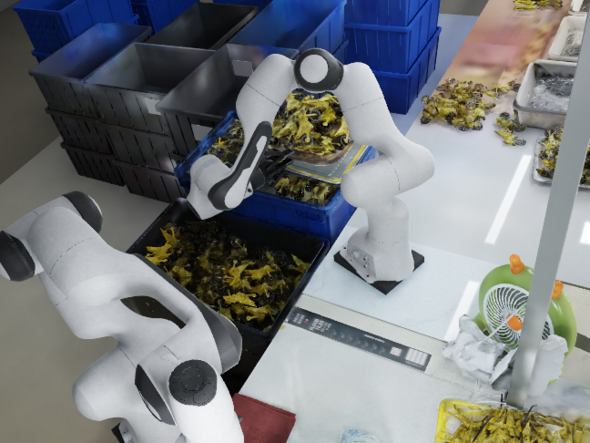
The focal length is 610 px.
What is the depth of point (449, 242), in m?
1.85
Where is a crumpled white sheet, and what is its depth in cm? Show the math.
Pixel: (481, 370)
Opposite edges: (469, 378), (492, 340)
Size in pixels = sqrt((492 - 469)^2 + (378 - 340)^2) = 44 px
Actual size: about 10.9 cm
Distance = focal length * actual size / size in pixels = 610 * 10.9 / 44 = 151.1 cm
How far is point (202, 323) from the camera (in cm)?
97.0
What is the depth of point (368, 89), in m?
1.51
